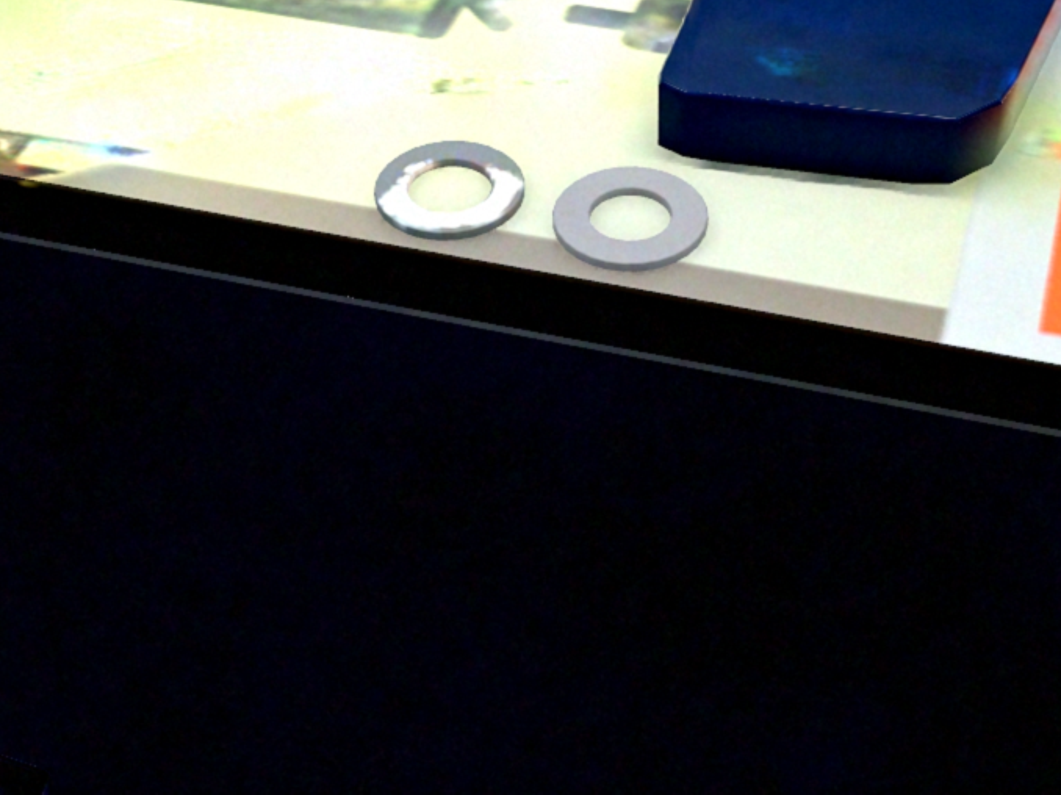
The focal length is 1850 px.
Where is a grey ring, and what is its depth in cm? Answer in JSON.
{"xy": [564, 216], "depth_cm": 69.1}
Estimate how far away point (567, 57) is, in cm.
77.5
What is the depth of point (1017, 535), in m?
1.568
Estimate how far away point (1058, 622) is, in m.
1.501
